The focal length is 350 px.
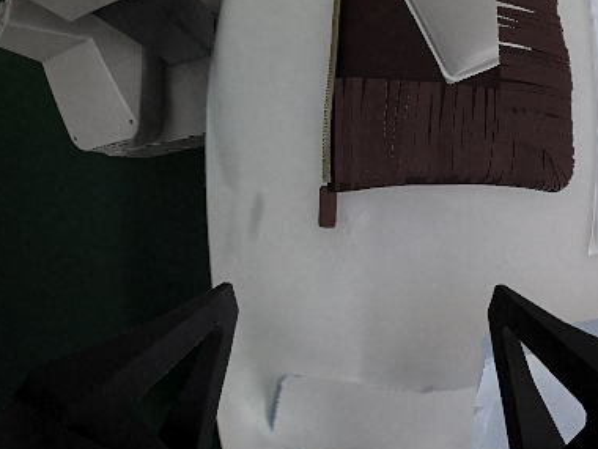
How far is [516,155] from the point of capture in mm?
192

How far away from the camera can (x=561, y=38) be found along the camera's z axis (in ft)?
0.55

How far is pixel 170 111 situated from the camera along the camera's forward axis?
80.3 cm

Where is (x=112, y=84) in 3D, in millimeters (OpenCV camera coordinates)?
(-410, -276, 638)

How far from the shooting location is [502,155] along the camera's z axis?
7.64 inches

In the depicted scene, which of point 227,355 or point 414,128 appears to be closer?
point 227,355

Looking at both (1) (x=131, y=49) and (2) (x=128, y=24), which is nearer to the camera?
(2) (x=128, y=24)

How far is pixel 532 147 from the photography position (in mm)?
188

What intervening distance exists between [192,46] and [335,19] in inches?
23.89

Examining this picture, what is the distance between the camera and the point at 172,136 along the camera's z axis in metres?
0.81

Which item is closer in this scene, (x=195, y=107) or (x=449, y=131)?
(x=449, y=131)

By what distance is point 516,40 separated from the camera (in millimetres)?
172

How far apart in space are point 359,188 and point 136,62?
27.59 inches

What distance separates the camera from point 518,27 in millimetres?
170

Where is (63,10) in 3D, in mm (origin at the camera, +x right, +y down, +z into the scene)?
(-386, -302, 391)

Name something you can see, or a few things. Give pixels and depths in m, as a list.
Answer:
- brown pleated bag (416, 142): 0.202 m

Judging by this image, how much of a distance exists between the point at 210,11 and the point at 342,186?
747 mm

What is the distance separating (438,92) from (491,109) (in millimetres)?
37
